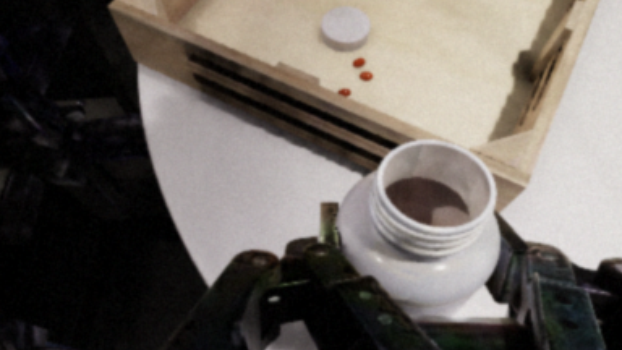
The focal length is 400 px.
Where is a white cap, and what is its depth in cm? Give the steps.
Position in the image: (337, 36)
Edges: (321, 29), (369, 29)
Apparent size = 369 - 321 = 48 px
Actual size ~ 3.9 cm
Distance = focal length * actual size / apparent size = 400 * 3.9 / 48 = 32.5 cm
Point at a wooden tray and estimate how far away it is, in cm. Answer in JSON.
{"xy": [486, 91], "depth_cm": 30.9}
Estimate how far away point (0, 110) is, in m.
0.358
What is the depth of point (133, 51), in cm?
31.6
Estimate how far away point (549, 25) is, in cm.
33.4
